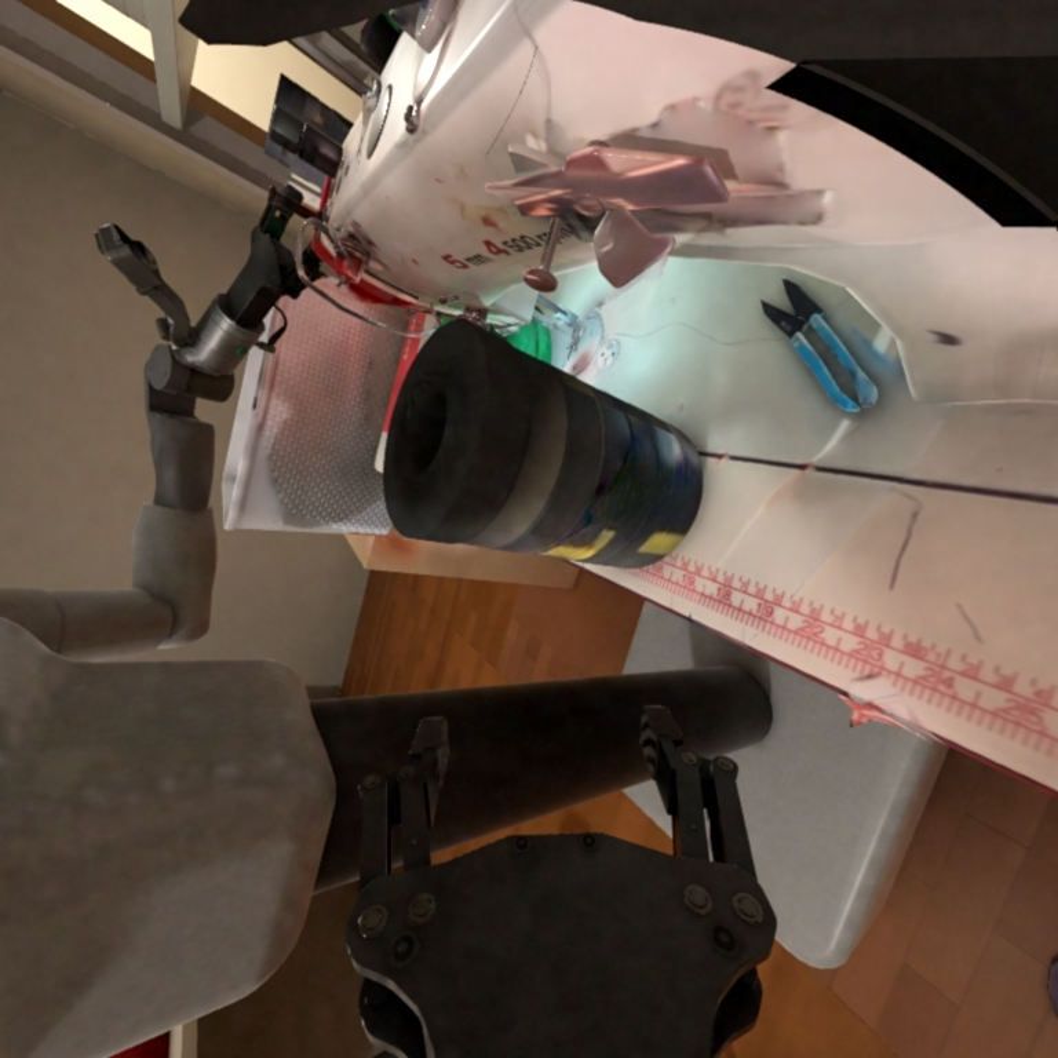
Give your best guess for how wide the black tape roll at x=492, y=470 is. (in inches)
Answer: About 4.0 inches.
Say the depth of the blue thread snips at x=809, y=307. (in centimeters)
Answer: About 25.2 centimeters.
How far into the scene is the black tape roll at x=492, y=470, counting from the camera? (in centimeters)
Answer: About 19.2 centimeters.
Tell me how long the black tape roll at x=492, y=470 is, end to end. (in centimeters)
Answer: About 19.7 centimeters.
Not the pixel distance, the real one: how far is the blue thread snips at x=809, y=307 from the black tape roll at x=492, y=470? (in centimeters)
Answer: About 21.3 centimeters.
